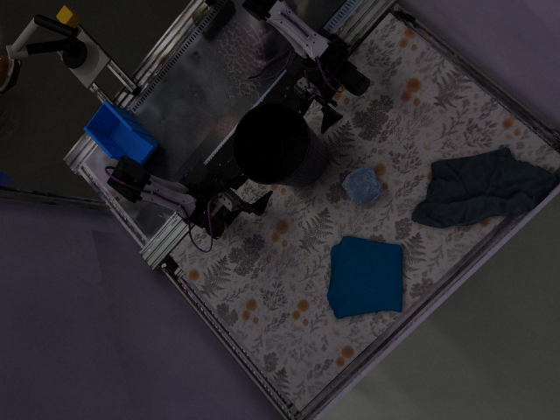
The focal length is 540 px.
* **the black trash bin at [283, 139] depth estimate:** 1.80m
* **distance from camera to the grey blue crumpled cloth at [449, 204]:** 1.59m
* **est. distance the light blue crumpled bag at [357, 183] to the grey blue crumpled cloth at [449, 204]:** 0.28m
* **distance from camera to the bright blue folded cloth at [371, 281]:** 1.65m
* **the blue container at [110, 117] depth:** 1.98m
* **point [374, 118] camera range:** 1.70m
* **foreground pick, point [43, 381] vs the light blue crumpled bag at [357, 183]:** point [43, 381]
